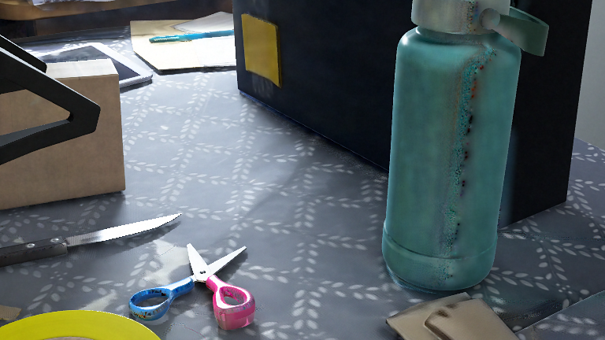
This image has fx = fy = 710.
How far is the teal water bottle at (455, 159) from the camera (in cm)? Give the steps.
Real size: about 8.8 cm
Edges: (390, 154), (505, 164)
Apparent size = sqrt((505 - 390)^2 + (164 - 154)^2) = 115 px
Depth = focal length * real size / apparent size = 710 * 8.8 / 115 = 54.3 cm
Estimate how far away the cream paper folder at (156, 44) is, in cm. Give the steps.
Real size: about 9.1 cm
Edges: (132, 45), (192, 44)
Apparent size = sqrt((192 - 132)^2 + (45 - 44)^2) = 60 px
Depth = focal length * real size / apparent size = 710 * 9.1 / 60 = 107.7 cm
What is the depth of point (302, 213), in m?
0.690
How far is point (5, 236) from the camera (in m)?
0.640
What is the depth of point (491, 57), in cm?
49.1
